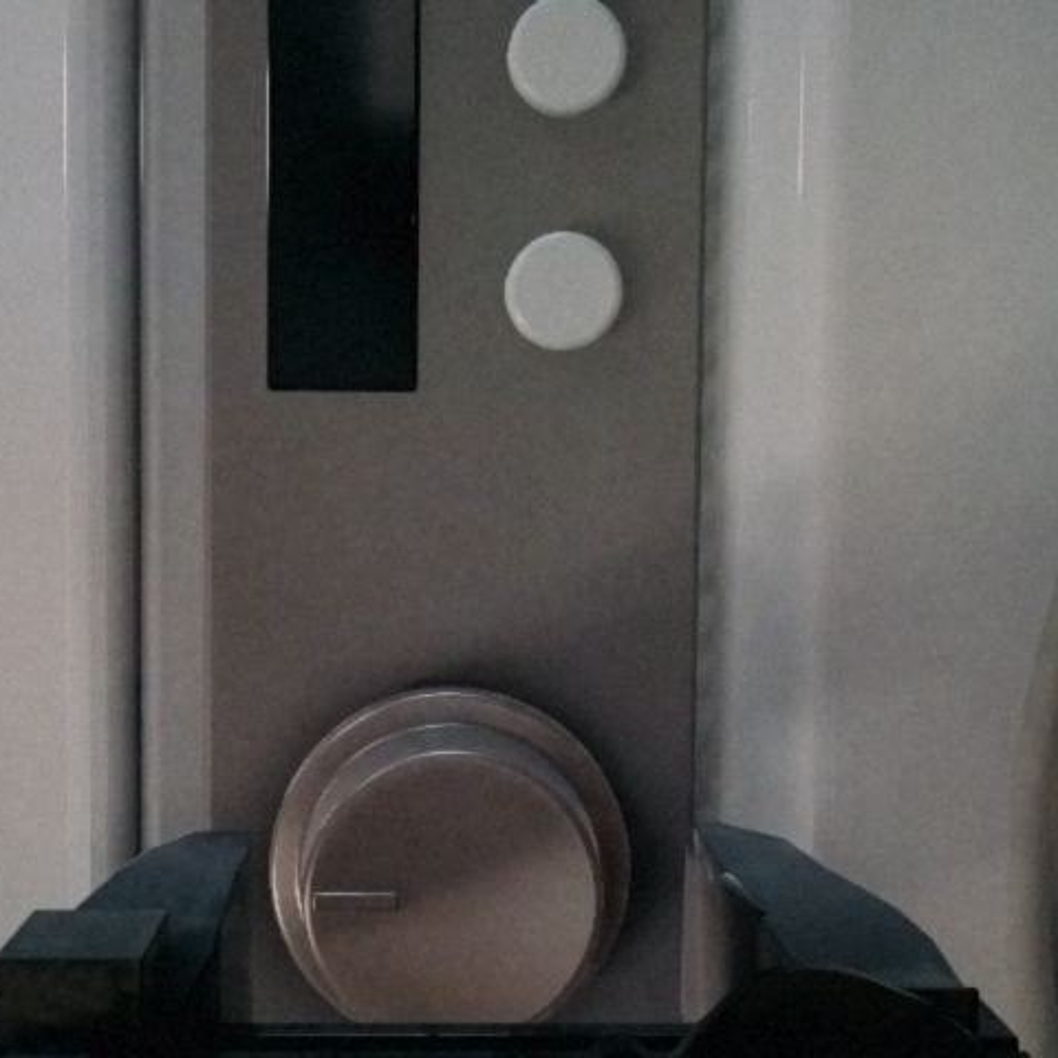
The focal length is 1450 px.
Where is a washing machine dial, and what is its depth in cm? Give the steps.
Location: (468, 845)
Opposite edges: (268, 854), (629, 854)
Size in the image = 629 − 268 = 361 px
Physical size ≈ 4.9 cm
Depth = focal length × physical size ÷ size in the image = 1450 × 4.9 ÷ 361 = 19.7 cm
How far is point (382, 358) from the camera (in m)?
0.198
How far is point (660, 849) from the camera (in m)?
0.204
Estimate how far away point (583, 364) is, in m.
0.200
